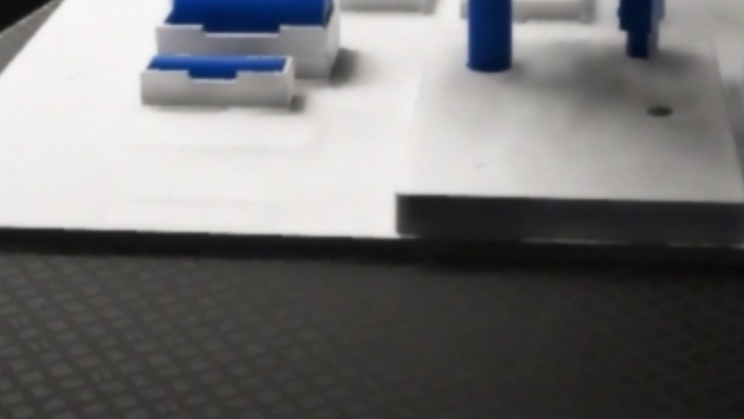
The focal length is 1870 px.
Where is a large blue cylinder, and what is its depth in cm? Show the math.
Position in the image: (247, 11)
Endpoints: (172, 5), (331, 5)
Size in pixels = 331 - 172 = 159 px
Physical size: about 6.1 cm
Depth = focal length * physical size / size in pixels = 1870 * 6.1 / 159 = 71.7 cm
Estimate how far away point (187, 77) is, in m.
0.684
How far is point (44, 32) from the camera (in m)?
0.777
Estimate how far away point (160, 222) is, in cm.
58.8
